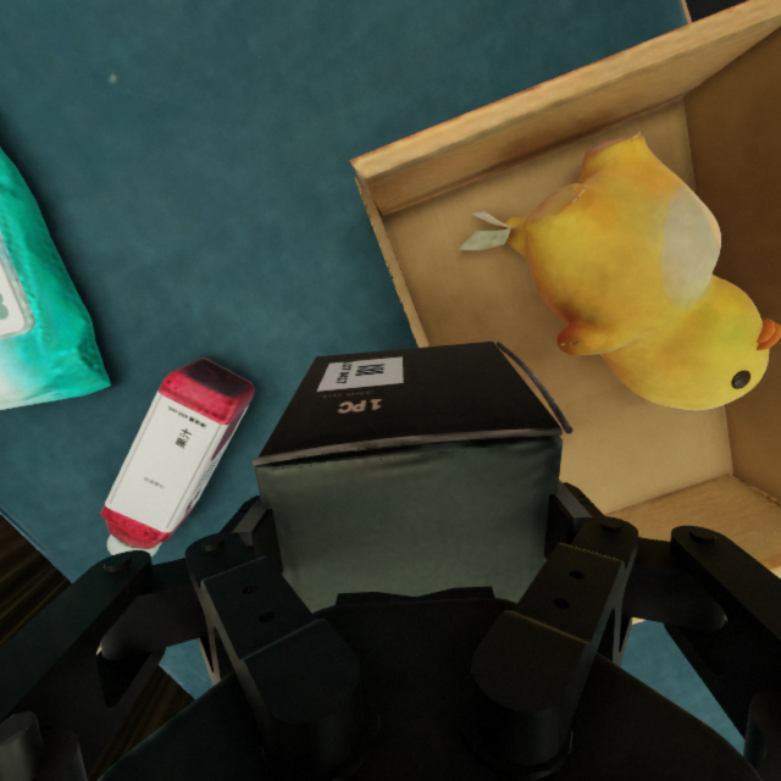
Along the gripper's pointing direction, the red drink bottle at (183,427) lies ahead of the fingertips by one hundred sixty-four millimetres.
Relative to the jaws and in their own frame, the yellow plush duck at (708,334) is one hundred ninety-one millimetres to the right, fifty millimetres up and one hundred twenty-four millimetres forward.
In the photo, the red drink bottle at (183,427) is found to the left of the gripper.
